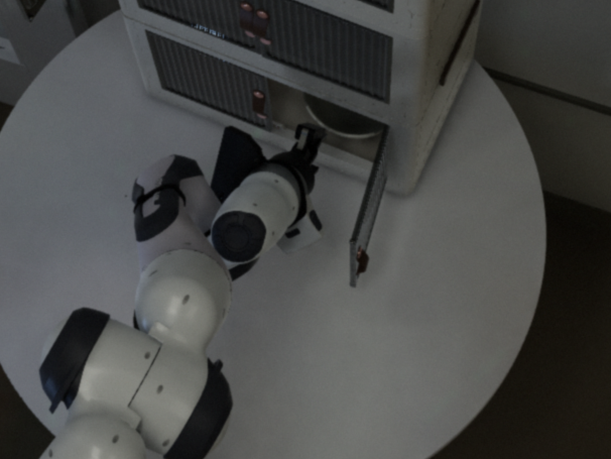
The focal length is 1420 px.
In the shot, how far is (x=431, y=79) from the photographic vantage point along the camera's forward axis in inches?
76.60

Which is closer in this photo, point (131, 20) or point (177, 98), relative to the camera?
point (131, 20)

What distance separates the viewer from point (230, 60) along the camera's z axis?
6.783 feet

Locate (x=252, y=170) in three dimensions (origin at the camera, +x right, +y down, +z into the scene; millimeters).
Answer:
(-72, -80, 1941)

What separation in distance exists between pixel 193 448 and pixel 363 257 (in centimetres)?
60.6

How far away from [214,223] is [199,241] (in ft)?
0.440

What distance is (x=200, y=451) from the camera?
1523mm

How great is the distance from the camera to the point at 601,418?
2869 millimetres

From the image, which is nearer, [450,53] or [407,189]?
[450,53]

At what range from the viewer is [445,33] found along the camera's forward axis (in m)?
1.907

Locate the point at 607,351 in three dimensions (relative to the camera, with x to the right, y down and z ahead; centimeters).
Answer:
(62.0, 25.0, 291.6)

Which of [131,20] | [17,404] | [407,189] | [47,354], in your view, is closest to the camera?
[47,354]

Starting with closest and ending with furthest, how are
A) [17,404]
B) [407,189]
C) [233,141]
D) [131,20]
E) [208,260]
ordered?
[208,260] < [233,141] < [131,20] < [407,189] < [17,404]

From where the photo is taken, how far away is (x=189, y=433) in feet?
4.958

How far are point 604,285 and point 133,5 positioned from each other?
1.342 metres

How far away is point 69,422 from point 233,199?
1.469 feet

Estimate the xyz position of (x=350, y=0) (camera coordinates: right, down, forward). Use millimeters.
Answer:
(55, -281, 1743)

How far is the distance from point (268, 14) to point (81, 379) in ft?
2.001

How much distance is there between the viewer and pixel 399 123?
6.626 feet

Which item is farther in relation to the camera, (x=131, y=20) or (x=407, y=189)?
(x=407, y=189)

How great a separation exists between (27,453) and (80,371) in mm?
1452

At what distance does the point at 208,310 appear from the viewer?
1562 millimetres

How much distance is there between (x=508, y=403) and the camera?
9.463 ft
